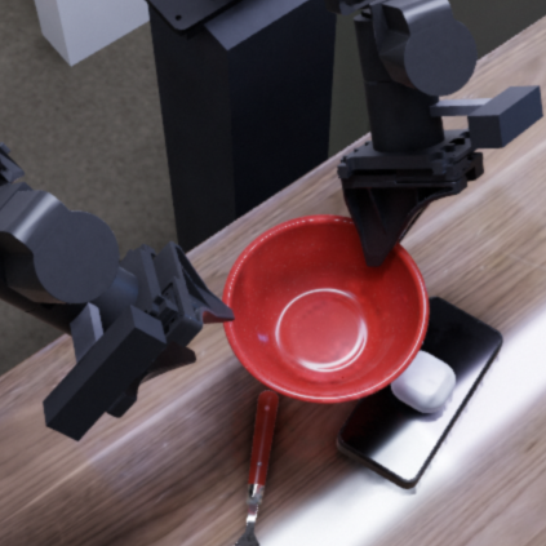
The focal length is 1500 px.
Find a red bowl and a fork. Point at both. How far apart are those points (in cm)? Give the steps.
Red bowl: at (343, 343), depth ~ 122.3 cm
Fork: at (249, 541), depth ~ 123.6 cm
Gap across the image ~ 18.2 cm
Depth gap = 123.6 - 122.3 = 1.3 cm
Total distance = sqrt(gap across the image**2 + depth gap**2) = sqrt(18.2**2 + 1.3**2) = 18.2 cm
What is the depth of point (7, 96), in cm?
241.1
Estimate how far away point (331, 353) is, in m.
1.22
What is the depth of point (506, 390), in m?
1.32
